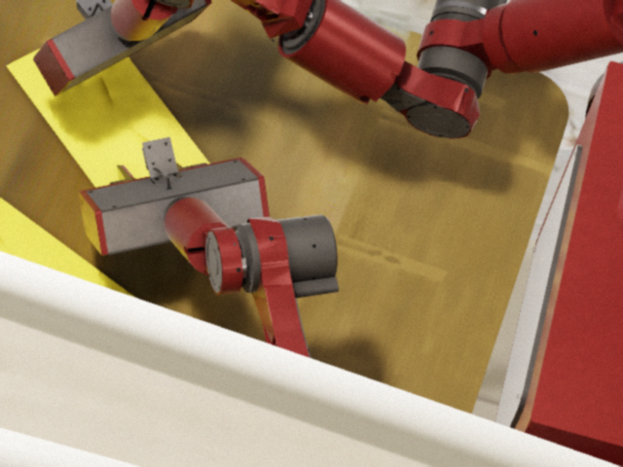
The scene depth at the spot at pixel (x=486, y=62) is 2.24m.
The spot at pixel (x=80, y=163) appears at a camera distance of 2.34m.
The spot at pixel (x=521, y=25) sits 2.15m from the camera.
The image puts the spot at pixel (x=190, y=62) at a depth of 2.41m.
